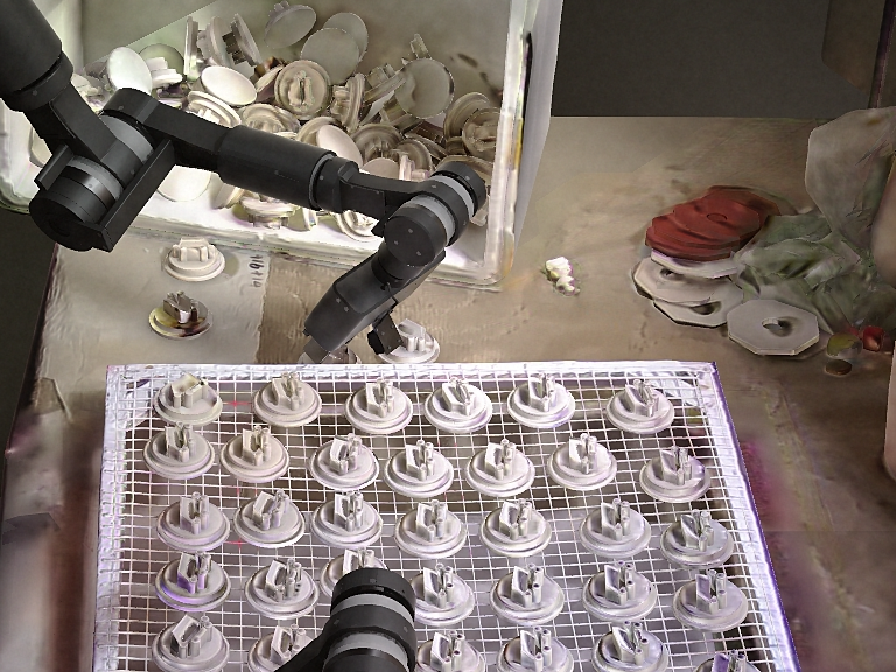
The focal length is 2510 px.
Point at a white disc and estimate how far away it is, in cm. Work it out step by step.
Pixel: (197, 260)
Edges: (163, 259), (225, 259)
Apparent size = 225 − 163 = 62 px
True size ≈ 6.7 cm
Depth = focal length × true size ÷ apparent size = 2510 × 6.7 ÷ 62 = 271.2 cm
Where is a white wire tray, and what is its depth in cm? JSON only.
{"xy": [691, 390], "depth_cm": 249.7}
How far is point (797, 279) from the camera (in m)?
2.684
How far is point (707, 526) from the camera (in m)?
2.281
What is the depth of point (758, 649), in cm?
218.9
